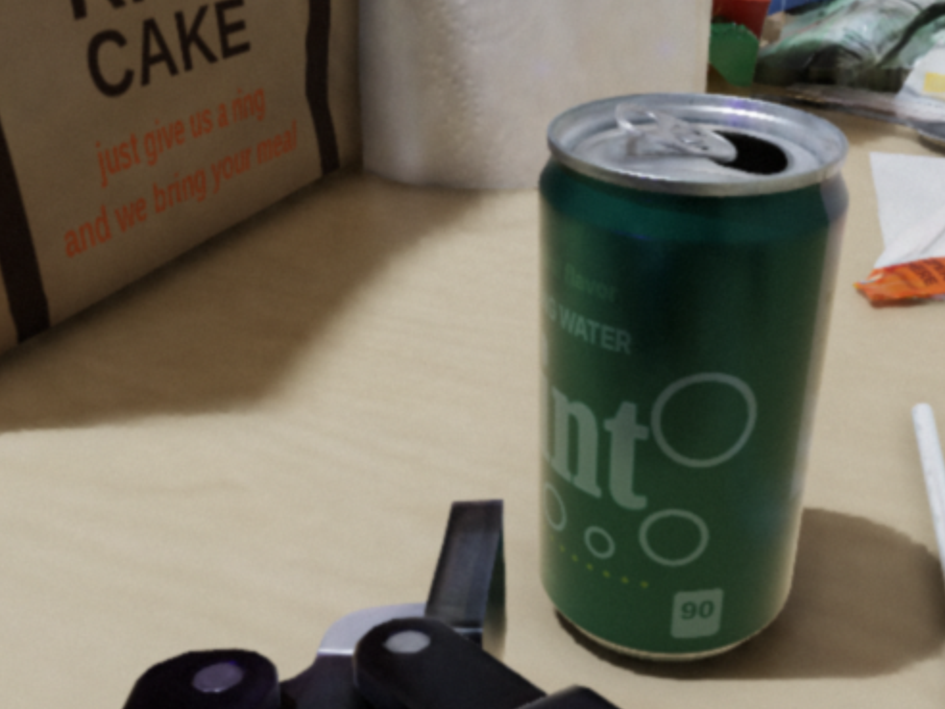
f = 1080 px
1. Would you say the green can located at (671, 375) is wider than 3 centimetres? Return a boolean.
true
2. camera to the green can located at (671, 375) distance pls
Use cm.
18.7 centimetres
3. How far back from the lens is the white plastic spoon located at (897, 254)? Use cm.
41.2 centimetres
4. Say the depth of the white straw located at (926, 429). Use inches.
11.7 inches
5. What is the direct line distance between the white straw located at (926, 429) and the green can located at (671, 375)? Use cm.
13.7 centimetres
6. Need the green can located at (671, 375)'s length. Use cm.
11.4 centimetres
